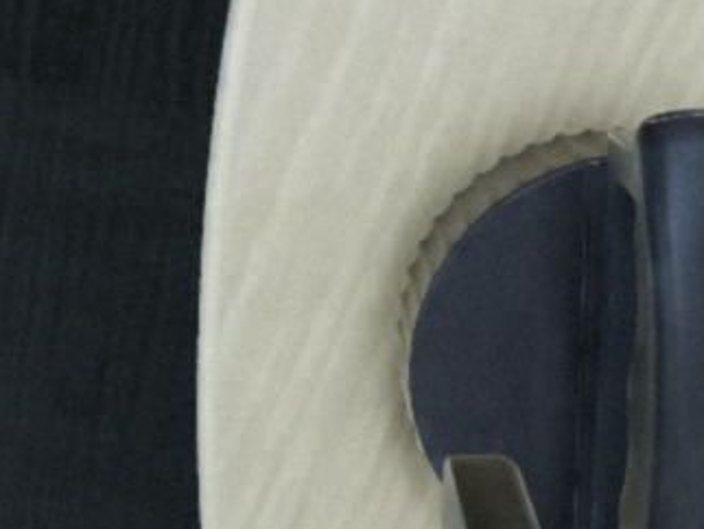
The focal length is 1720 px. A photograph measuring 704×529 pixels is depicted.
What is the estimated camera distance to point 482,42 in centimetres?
27.0

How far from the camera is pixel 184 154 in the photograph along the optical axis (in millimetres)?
970

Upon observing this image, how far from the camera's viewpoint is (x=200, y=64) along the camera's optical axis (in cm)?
95.6

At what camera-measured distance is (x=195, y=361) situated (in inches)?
39.52

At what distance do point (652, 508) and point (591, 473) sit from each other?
4.4 centimetres

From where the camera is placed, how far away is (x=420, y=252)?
273mm

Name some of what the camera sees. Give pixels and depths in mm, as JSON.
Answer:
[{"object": "black lid", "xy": [702, 359], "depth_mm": 216}]

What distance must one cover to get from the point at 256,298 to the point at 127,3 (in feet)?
2.27

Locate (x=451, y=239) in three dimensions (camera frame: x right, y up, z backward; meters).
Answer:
(0.015, 0.004, -0.260)

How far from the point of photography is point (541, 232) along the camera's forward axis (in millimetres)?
257

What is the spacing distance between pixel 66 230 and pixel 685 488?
2.577ft

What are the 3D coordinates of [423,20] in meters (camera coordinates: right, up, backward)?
(0.011, 0.038, -0.268)

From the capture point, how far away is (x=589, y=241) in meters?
0.26

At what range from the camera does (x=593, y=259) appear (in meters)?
0.26
